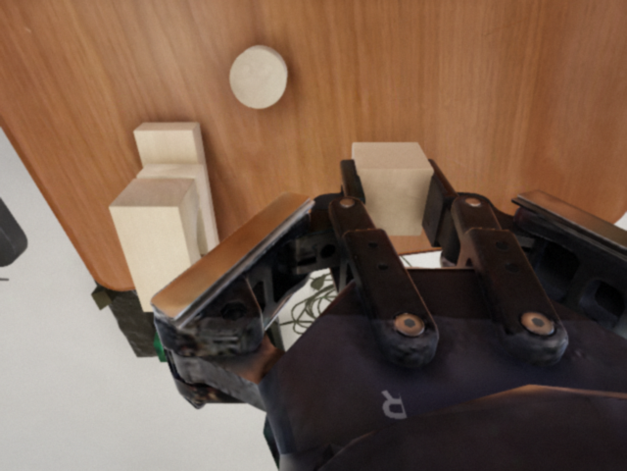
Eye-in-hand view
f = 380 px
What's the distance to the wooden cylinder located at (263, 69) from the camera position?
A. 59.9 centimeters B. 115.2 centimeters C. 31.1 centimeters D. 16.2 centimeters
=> D
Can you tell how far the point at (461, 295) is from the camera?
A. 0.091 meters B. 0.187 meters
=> A
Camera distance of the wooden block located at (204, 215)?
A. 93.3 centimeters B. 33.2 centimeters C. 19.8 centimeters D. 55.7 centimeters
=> C
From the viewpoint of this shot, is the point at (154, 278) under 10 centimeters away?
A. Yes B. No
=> B
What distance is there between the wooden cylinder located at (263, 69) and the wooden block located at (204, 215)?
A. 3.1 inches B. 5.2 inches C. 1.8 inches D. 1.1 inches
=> A
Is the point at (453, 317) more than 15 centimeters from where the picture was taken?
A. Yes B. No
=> B
